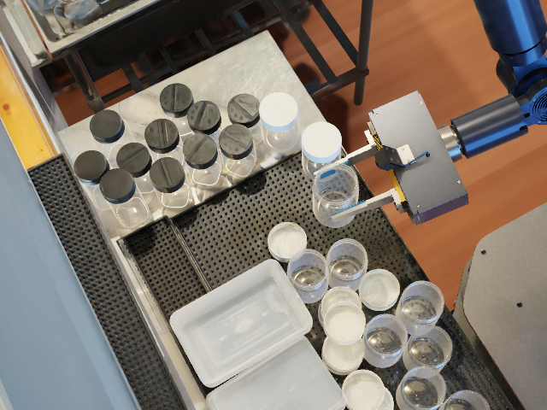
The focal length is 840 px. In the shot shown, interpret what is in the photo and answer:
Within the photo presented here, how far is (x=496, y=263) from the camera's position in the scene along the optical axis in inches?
73.55

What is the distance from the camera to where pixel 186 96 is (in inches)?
52.68

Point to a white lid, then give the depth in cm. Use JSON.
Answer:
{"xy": [385, 293], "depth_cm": 128.5}

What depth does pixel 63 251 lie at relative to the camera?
45.16 inches

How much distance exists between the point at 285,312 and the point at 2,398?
71.7 centimetres

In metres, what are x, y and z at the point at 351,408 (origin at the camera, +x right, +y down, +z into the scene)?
(0.111, 0.289, 1.188)

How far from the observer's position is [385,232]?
1325 millimetres

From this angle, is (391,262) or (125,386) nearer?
(125,386)

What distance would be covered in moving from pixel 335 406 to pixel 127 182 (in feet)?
1.470

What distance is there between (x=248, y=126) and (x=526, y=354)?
86.5 centimetres

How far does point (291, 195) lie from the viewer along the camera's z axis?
1361 mm

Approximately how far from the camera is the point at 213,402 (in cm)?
120.7

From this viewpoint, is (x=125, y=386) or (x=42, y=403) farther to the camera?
(x=125, y=386)

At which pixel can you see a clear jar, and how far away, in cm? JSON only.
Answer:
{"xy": [337, 186], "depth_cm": 118.2}

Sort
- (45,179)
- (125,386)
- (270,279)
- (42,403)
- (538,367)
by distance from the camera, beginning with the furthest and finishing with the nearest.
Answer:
(538,367) → (270,279) → (45,179) → (125,386) → (42,403)

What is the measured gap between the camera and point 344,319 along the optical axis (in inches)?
48.49

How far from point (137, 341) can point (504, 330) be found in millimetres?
975

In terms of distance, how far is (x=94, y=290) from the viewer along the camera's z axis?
3.773 ft

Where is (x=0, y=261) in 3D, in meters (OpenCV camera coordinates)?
(-0.258, 0.054, 0.794)
